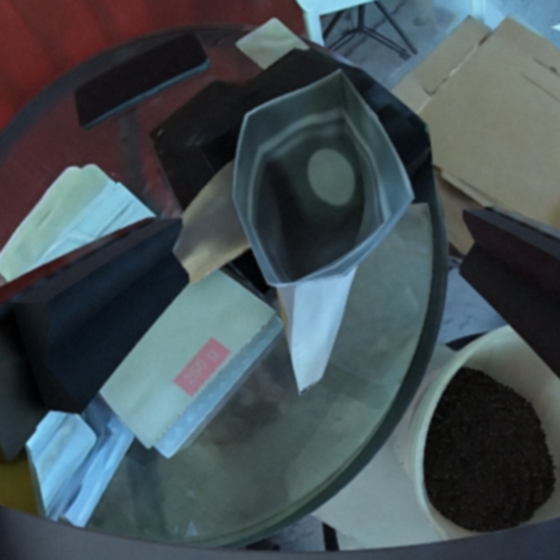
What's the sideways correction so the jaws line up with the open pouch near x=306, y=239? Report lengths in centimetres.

left: 0.8 cm

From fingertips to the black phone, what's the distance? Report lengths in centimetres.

40.9 cm

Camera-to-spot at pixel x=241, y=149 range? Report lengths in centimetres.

13.0 cm

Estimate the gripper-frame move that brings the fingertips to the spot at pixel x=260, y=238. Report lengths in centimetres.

left: 2.3 cm, down: 0.6 cm, forward: 2.1 cm

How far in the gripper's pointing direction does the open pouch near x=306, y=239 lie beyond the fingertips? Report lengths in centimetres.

8.7 cm

